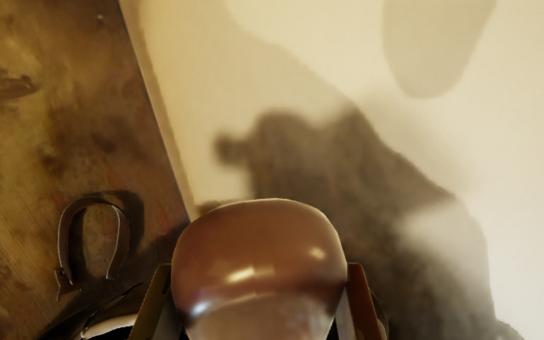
Need depth of the glossy reddish-brown container at pixel (241, 289) from the camera. (in inches) A rough figure will do.
Answer:
3 inches
If you measured from the camera, would the spot at (315, 235) or the spot at (529, 76) be closer?
Answer:
the spot at (315, 235)
What's the distance to the spot at (110, 84) from the camera position, in inches? A rough figure will do.
Answer:
13 inches
How far back from the lens is the spot at (280, 33), in inches? A rough figure will do.
Answer:
10 inches
Is it the spot at (415, 104) or the spot at (105, 106) that's farther from the camera?
Answer:
the spot at (105, 106)
Tell me how far into the scene the spot at (191, 102) sits, measured from the camera. (in inches) A rough figure will do.
Answer:
14 inches
